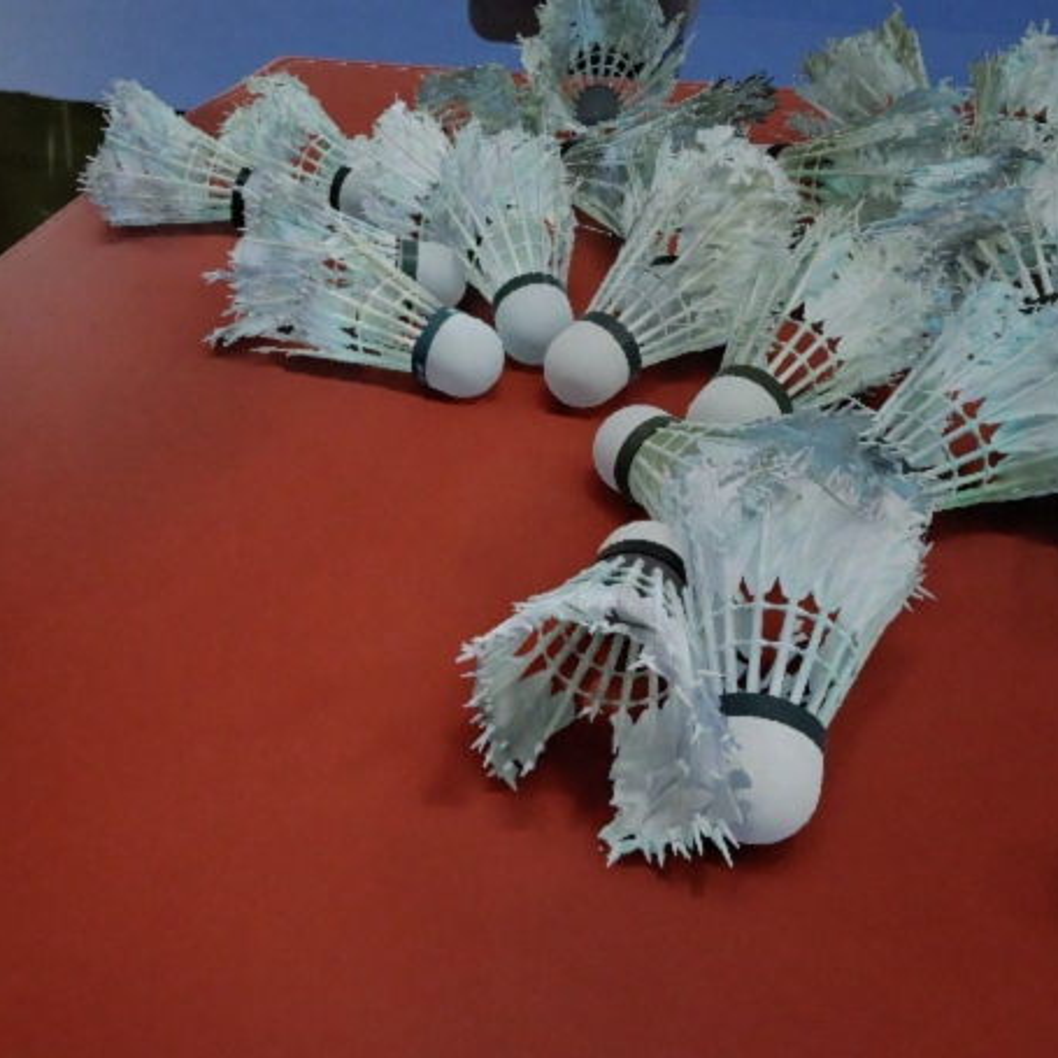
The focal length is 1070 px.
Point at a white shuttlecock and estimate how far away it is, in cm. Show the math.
Position in the image: (847, 103)
Edge pixels: (804, 99), (918, 39)
Span in pixels = √((918 - 804)² + (99 - 39)²) = 129 px
Actual span ≈ 5.2 cm
Distance from the camera = focal length × actual span / span in pixels = 1070 × 5.2 / 129 = 43.1 cm
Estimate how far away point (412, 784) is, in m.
0.237
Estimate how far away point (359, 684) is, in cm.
26.0
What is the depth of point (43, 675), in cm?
26.7
